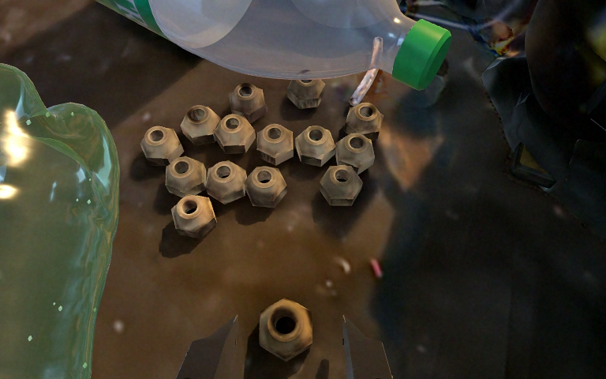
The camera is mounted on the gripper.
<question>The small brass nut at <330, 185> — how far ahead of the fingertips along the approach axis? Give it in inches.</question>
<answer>1.7</answer>
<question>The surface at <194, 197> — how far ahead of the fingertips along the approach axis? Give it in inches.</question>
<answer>1.4</answer>
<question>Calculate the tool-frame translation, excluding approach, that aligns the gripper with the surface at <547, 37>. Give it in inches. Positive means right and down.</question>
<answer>(4.8, -5.0)</answer>
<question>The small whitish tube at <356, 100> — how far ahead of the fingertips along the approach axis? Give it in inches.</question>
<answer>3.5</answer>
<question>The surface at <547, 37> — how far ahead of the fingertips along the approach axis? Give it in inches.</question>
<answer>1.5</answer>
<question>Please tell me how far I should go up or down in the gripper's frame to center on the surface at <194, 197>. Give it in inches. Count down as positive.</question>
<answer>-1.9</answer>
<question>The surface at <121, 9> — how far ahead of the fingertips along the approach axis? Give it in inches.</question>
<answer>3.5</answer>
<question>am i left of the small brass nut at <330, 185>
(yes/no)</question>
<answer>yes</answer>
